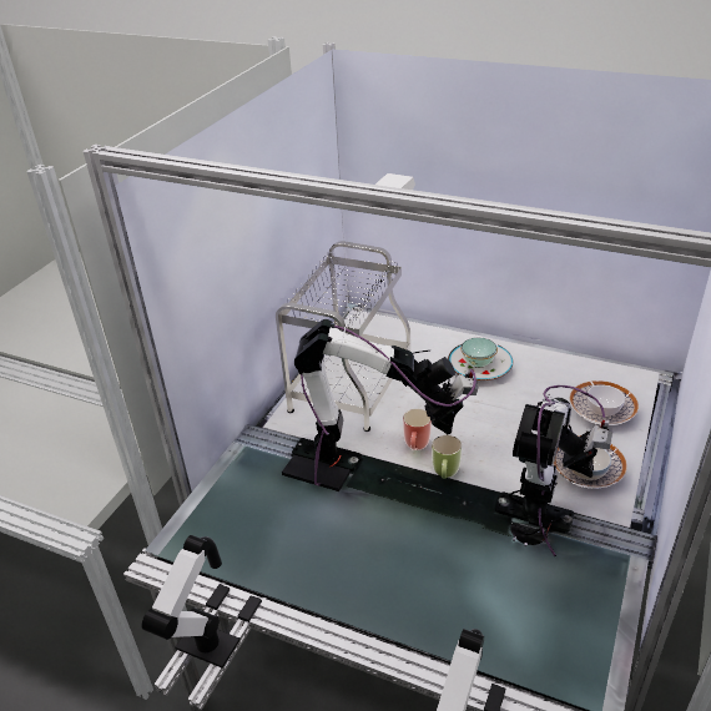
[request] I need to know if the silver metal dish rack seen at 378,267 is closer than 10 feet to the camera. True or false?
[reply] true
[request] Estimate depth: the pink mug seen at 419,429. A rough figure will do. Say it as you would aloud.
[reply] seven feet
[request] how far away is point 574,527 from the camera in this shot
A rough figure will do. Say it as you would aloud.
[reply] seven feet
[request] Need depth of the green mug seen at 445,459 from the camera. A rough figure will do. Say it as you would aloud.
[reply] seven feet
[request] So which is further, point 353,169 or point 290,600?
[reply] point 353,169
